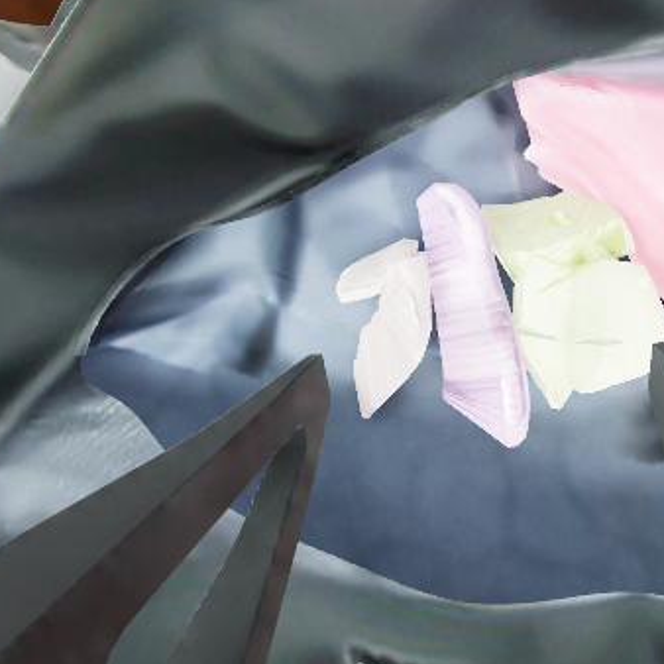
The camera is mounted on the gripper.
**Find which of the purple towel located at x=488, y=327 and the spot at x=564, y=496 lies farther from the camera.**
spot at x=564, y=496

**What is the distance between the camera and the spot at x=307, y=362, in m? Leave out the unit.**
0.115

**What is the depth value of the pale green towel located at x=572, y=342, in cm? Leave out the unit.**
20.9

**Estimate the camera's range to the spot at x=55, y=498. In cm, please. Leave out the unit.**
25.3

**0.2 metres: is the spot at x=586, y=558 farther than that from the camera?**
Yes.

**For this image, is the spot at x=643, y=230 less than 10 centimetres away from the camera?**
No.

